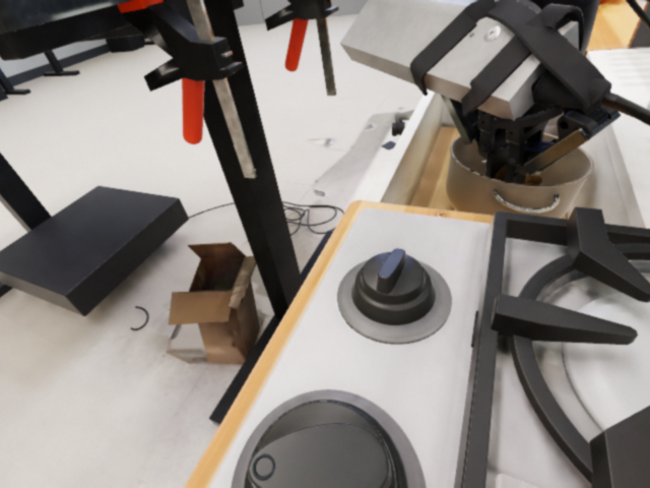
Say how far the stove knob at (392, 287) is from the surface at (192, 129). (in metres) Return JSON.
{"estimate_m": 0.345}
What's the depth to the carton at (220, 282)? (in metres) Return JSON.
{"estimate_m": 0.840}
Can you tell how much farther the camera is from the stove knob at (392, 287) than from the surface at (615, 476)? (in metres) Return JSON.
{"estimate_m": 0.056}
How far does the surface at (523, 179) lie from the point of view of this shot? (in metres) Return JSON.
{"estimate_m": 0.331}
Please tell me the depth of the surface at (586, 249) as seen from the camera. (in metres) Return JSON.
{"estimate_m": 0.140}
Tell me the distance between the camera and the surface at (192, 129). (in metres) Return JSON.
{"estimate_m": 0.394}
